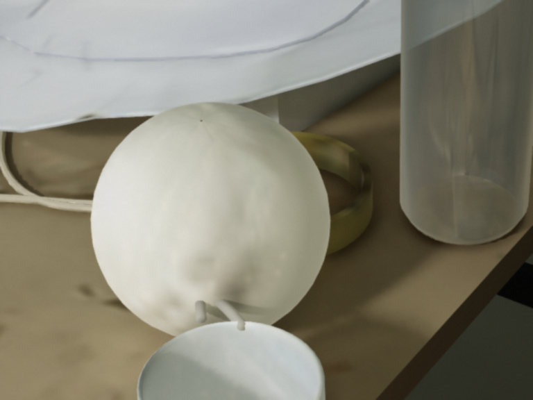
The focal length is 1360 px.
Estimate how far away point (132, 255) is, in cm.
53.0
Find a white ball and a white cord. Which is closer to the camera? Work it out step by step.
White ball: pixel (177, 206), depth ~ 52.0 cm
White cord: pixel (35, 198), depth ~ 67.0 cm
Depths: 52.0 < 67.0
Answer: white ball
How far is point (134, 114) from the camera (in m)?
0.643
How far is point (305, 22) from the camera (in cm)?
67.1
